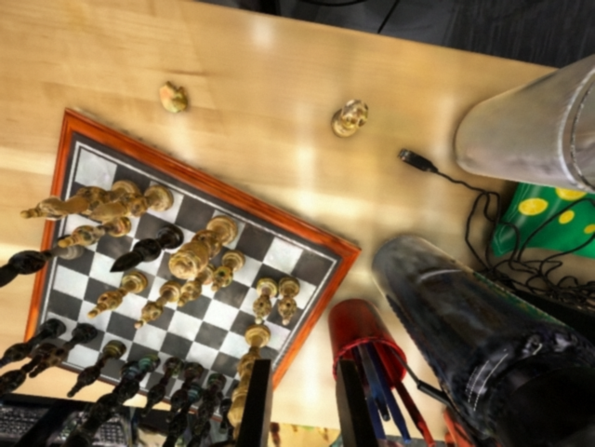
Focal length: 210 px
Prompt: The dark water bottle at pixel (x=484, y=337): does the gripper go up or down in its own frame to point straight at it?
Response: Down.

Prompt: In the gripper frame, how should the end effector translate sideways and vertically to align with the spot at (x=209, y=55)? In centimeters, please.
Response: Left 9.8 centimeters, up 19.3 centimeters.

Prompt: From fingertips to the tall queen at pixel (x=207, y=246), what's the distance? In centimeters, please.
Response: Roughly 14.4 centimeters.

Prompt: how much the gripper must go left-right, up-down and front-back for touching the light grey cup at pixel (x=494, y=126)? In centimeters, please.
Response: Right 17.4 centimeters, up 11.5 centimeters, forward 14.1 centimeters.

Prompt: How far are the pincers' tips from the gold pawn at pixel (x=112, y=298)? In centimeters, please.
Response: Roughly 25.3 centimeters.

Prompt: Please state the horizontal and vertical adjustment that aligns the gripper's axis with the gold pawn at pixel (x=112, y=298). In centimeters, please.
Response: Left 20.8 centimeters, down 6.1 centimeters.

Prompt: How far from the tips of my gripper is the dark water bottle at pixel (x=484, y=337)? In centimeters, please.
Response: Roughly 11.7 centimeters.

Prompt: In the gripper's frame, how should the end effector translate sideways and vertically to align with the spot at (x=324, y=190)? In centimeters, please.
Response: Right 3.2 centimeters, up 4.7 centimeters.

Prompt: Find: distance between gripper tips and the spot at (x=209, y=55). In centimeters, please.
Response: Roughly 29.9 centimeters.

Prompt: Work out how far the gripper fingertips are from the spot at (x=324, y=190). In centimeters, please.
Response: Roughly 20.9 centimeters.

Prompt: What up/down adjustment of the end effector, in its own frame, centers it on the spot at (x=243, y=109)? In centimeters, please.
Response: Up 14.0 centimeters.

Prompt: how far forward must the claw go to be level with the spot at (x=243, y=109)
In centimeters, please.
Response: Roughly 20.5 centimeters.

